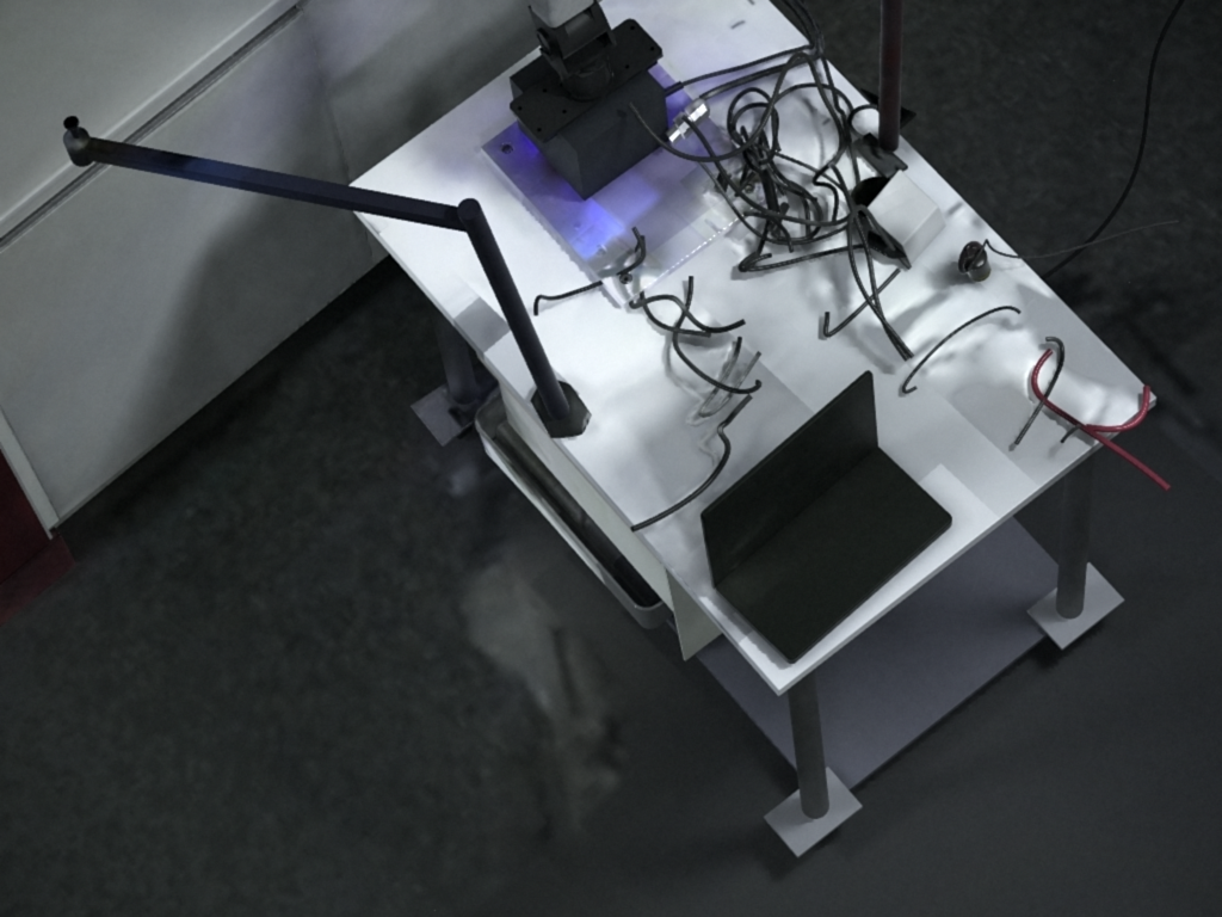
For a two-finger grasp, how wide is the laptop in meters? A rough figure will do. 0.3 meters
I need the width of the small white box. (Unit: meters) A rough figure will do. 0.1 meters
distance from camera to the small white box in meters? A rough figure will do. 4.5 meters
